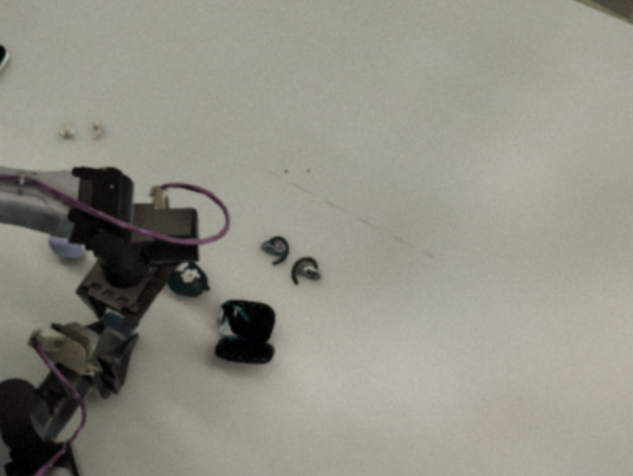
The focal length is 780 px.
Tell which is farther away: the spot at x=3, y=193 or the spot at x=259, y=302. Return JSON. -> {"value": "spot at x=259, y=302"}
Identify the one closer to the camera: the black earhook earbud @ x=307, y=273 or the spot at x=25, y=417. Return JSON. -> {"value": "spot at x=25, y=417"}
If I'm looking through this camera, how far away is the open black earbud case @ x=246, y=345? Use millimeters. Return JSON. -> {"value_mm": 1074}
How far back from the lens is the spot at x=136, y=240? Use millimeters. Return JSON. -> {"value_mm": 880}
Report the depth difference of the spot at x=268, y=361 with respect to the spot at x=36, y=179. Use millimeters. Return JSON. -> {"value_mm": 243}
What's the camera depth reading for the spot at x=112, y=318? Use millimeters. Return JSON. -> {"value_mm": 1059}
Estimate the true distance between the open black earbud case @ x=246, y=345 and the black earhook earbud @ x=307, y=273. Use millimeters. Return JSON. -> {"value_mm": 146}
